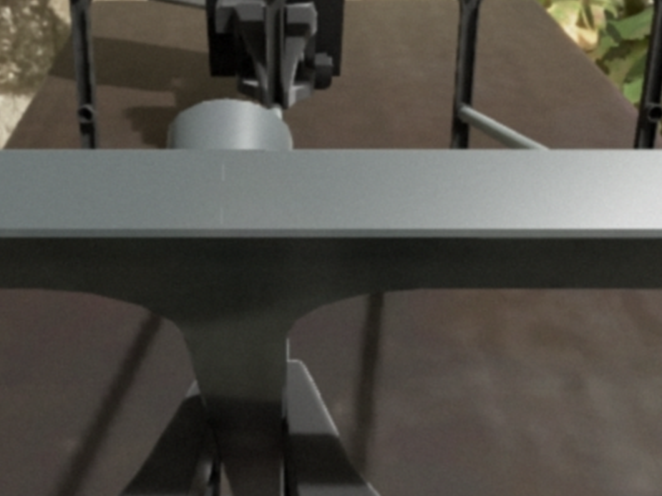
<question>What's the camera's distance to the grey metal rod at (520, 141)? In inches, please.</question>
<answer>Approximately 15.4 in</answer>
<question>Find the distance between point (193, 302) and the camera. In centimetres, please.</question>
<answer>Approximately 7.2 cm</answer>
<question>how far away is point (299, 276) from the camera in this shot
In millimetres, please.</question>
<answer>Approximately 67 mm</answer>
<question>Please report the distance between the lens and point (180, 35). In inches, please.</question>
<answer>Approximately 34.8 in</answer>
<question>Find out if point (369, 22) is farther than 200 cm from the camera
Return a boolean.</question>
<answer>False</answer>
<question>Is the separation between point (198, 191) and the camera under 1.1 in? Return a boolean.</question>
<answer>False</answer>
